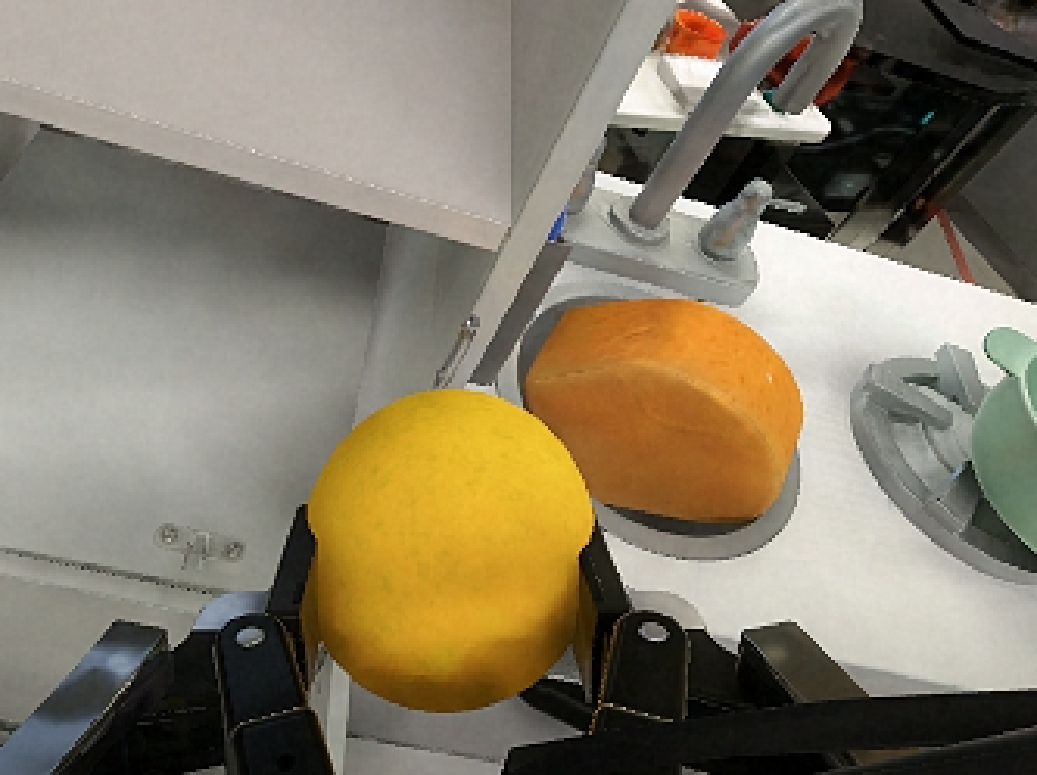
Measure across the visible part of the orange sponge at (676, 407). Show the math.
Real span ≈ 12.3 cm
Edges: (526, 377), (800, 432)
Span in the image = √((800 − 526)² + (432 − 377)²) = 279 px
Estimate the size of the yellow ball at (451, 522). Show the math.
Real span ≈ 6.1 cm
Edges: (451, 389), (451, 711)
Span in the image = 711 − 389 = 322 px
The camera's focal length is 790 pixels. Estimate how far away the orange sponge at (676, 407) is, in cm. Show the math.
Depth = focal length × real span / span in the image = 790 × 12.3 / 279 = 34.8 cm
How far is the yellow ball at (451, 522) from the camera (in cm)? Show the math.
Depth = focal length × real span / span in the image = 790 × 6.1 / 322 = 15.0 cm
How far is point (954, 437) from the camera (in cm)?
41.7
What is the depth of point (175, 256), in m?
0.482
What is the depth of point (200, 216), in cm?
51.1
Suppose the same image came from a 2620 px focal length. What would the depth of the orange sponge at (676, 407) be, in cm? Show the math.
Depth = focal length × real span / span in the image = 2620 × 12.3 / 279 = 115.5 cm
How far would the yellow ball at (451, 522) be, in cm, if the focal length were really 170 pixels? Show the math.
Depth = focal length × real span / span in the image = 170 × 6.1 / 322 = 3.2 cm
